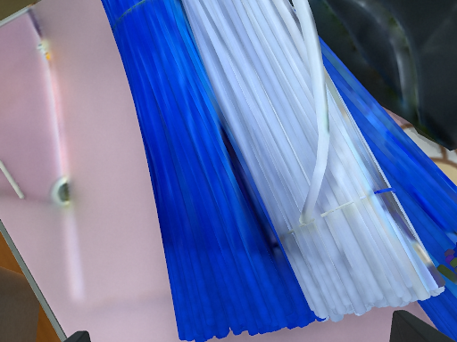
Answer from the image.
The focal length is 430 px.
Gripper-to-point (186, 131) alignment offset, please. 0.028 metres to the left and 0.004 metres up.
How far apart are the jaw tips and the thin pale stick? ~0.259 metres.
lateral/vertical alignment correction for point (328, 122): 0.045 metres to the right and 0.025 metres up.
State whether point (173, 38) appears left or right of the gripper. Left.
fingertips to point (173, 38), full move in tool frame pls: 0.039 metres to the left, 0.053 metres up and 0.211 metres forward.
